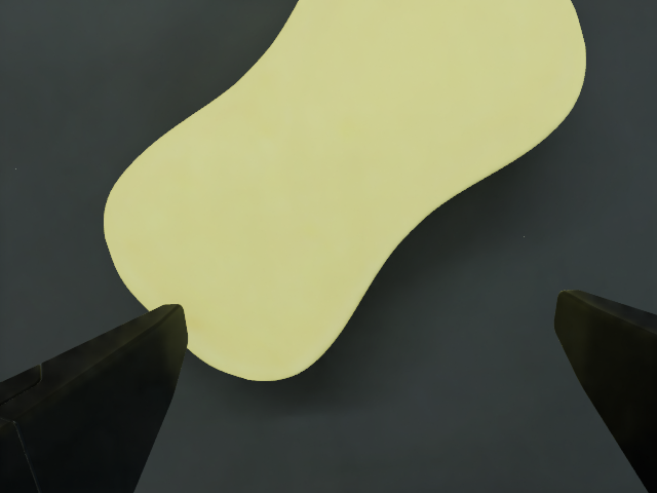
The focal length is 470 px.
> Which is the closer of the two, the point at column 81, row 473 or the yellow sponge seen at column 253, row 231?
the point at column 81, row 473
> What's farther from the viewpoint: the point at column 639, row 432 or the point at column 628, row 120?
the point at column 628, row 120
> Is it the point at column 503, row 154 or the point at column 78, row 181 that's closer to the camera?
the point at column 503, row 154
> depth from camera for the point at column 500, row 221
26.5 centimeters
